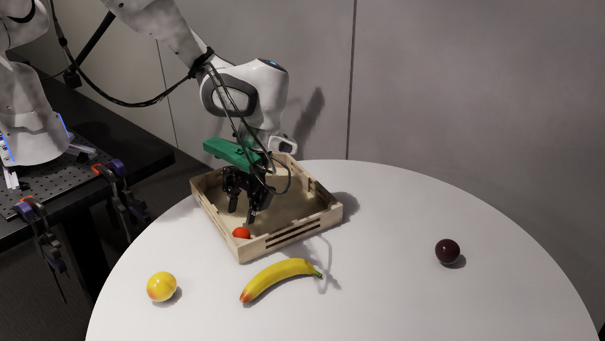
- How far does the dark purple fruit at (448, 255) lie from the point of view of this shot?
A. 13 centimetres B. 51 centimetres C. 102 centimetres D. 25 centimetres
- C. 102 centimetres
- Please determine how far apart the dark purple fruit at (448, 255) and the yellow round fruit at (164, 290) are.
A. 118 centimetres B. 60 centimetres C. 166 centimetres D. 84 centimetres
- B. 60 centimetres
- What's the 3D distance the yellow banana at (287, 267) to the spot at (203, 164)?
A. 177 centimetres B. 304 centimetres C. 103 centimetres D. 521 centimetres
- A. 177 centimetres
